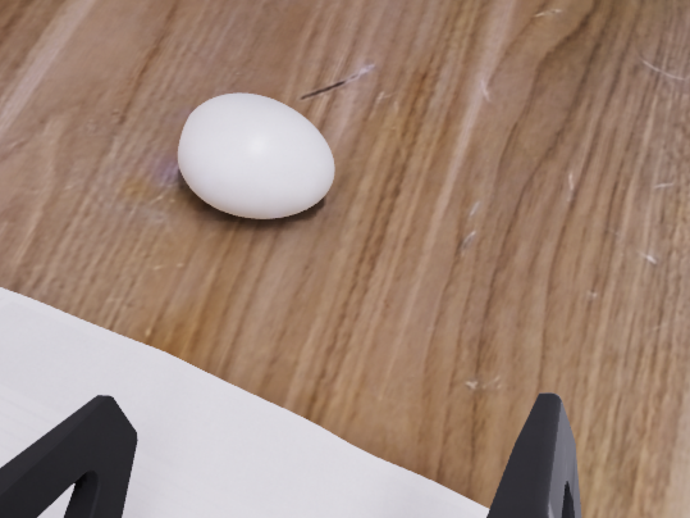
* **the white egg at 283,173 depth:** 46.3cm
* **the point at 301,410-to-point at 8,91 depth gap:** 9.7cm
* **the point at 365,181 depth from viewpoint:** 50.8cm
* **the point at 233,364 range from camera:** 44.7cm
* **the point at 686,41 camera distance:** 57.5cm
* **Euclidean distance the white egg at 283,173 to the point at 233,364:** 7.0cm
